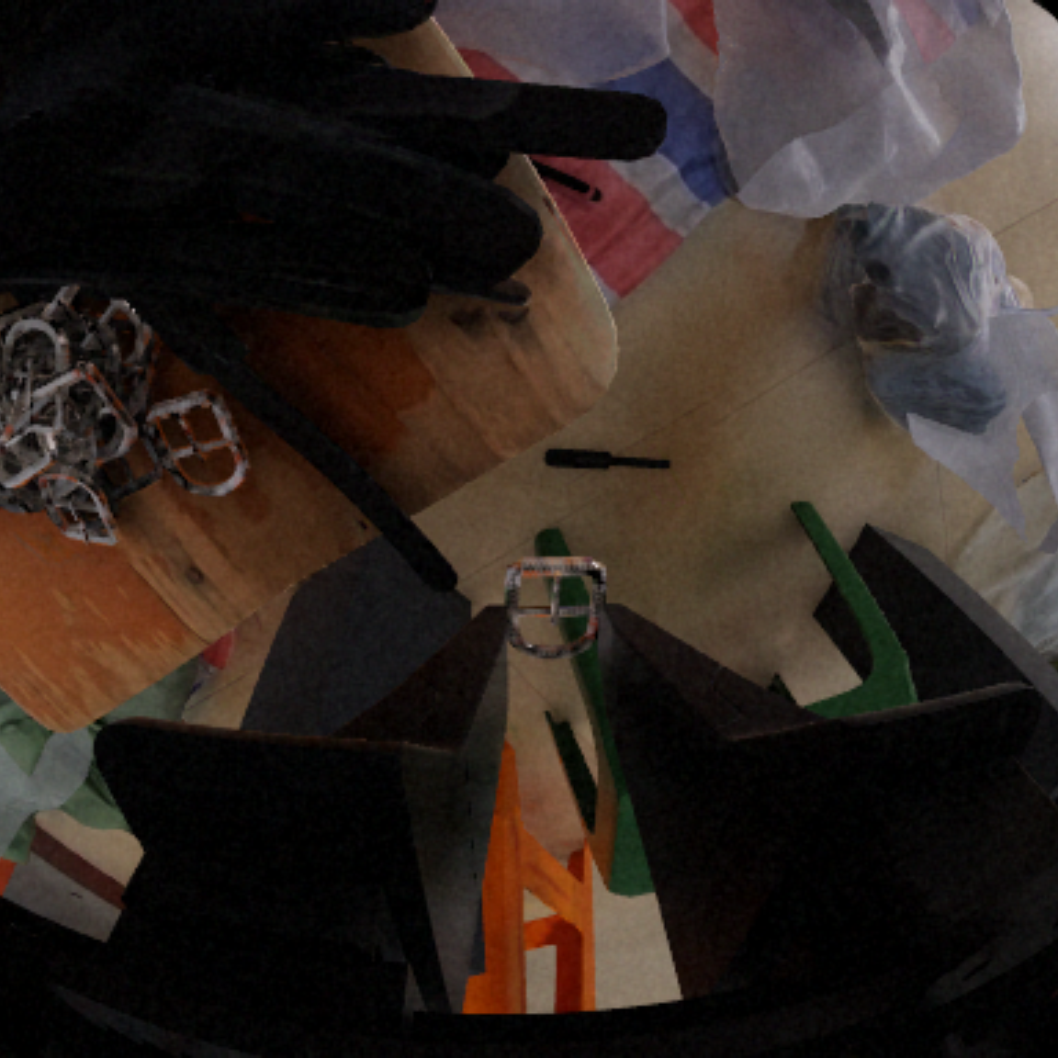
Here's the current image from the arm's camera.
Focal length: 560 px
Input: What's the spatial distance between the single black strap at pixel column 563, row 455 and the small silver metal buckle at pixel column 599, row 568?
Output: That's roughly 0.435 meters.
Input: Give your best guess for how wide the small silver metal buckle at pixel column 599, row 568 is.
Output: I'd estimate 0.018 meters.
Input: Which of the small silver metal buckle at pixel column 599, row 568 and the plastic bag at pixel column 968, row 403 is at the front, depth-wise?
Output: The small silver metal buckle is nearer.
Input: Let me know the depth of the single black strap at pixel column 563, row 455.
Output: 0.528 meters.
